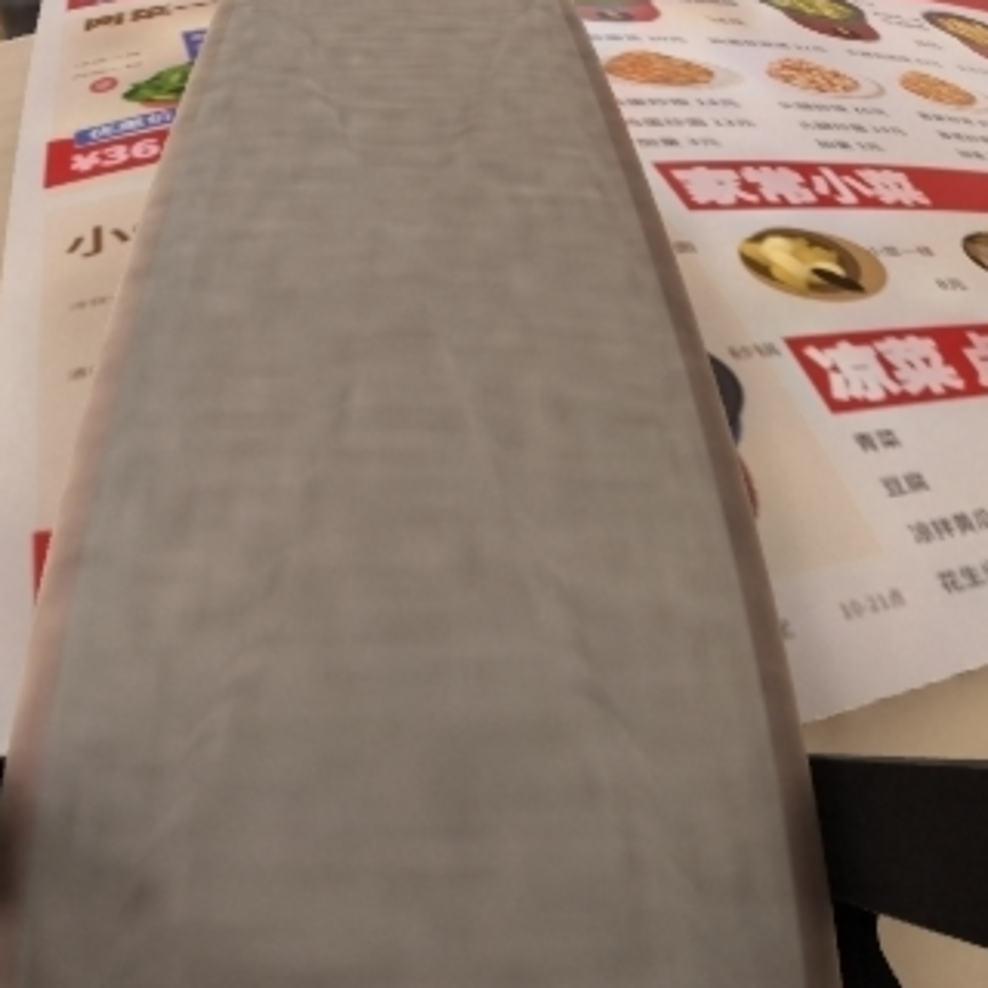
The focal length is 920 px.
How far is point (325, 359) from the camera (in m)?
0.077
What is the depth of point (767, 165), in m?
0.189
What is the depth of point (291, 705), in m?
0.061
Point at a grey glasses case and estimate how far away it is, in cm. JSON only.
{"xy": [402, 733], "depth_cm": 6.0}
